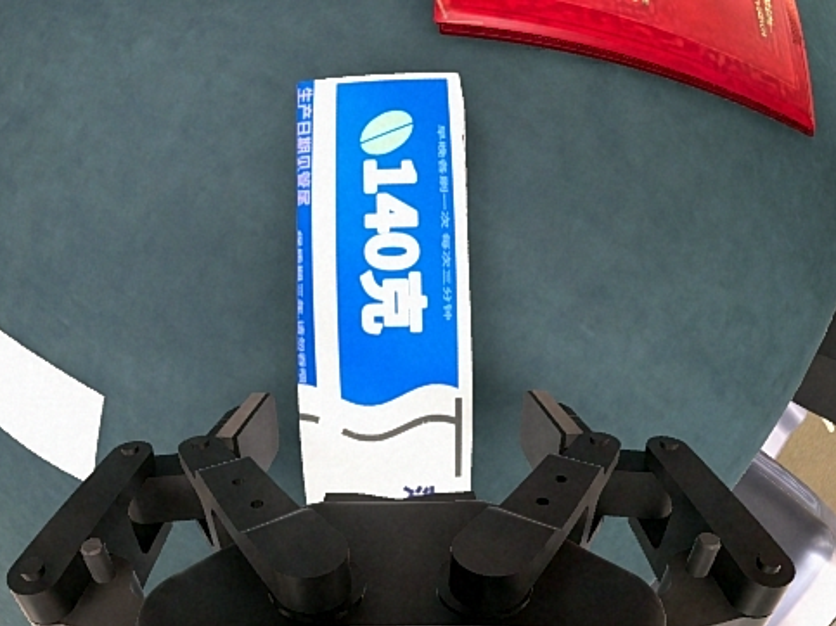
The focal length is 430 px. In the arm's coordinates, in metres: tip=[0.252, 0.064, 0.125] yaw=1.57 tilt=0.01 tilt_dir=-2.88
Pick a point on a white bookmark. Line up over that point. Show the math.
White bookmark: at (16, 384)
Spot straight below the gripper: (398, 385)
Offset right in the image ~ -0.221 m
Offset up in the image ~ -0.007 m
Image right, in the arm's axes = (cos(yaw), sin(yaw)) = (cos(1.57), sin(1.57)) = (0.001, 1.000)
Image up, in the arm's axes = (-sin(yaw), cos(yaw)) = (-1.000, 0.001)
Move = offset right * image right + offset up * image up = -0.221 * (0.001, 1.000) + (-0.007) * (-1.000, 0.001) = (0.007, -0.221) m
Target = tip + move = (0.252, 0.064) + (0.007, -0.221) = (0.259, -0.157) m
Length of the move = sqrt(0.007**2 + (-0.221)**2) = 0.221 m
Lined up to begin with (within 0.02 m)? 0.221 >= 0.02, so no
